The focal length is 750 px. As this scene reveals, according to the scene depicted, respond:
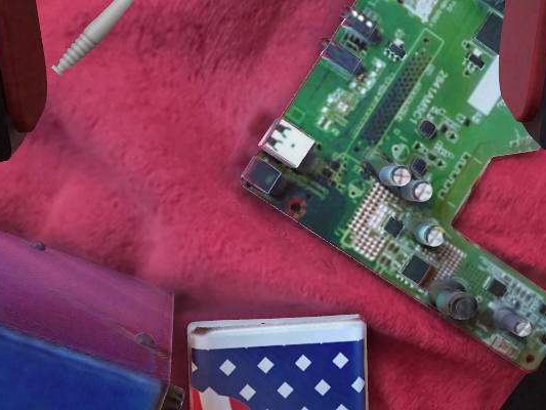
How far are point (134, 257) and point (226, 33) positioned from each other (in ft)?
0.319

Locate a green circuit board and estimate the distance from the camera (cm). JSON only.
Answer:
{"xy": [435, 71], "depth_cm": 31.4}

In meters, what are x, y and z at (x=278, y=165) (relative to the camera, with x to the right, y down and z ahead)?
(0.002, -0.016, 0.308)

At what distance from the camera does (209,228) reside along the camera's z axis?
296 mm

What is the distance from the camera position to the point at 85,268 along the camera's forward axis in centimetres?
28.1

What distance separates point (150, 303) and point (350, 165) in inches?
4.13

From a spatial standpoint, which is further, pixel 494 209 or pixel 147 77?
pixel 494 209

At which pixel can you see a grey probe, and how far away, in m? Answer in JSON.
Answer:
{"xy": [110, 18], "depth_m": 0.290}

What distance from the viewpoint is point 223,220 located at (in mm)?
297

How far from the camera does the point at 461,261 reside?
32.1cm

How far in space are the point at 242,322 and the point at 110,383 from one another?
0.127 m

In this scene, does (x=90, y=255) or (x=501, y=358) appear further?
(x=501, y=358)

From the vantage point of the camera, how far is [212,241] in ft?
0.971

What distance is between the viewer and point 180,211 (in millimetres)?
295

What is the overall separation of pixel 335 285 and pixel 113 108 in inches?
4.49

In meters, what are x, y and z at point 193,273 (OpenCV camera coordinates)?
(-0.032, 0.027, 0.294)

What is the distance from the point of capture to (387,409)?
12.65 inches

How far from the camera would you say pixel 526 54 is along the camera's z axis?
139 millimetres
